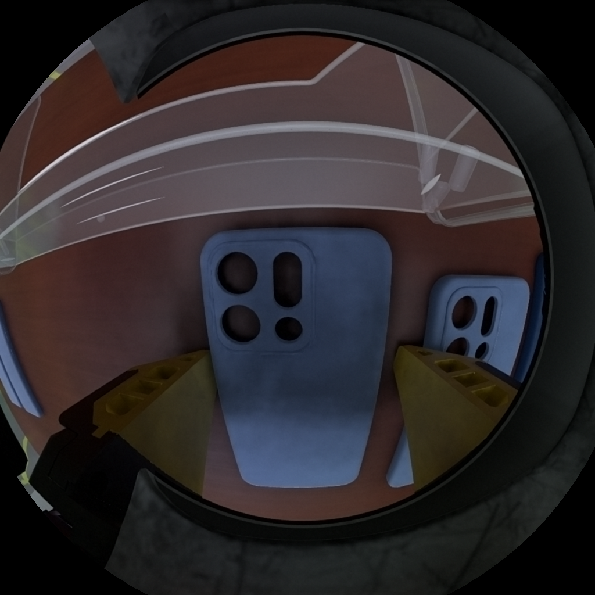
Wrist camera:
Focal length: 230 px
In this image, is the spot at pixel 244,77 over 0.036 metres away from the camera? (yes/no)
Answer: yes
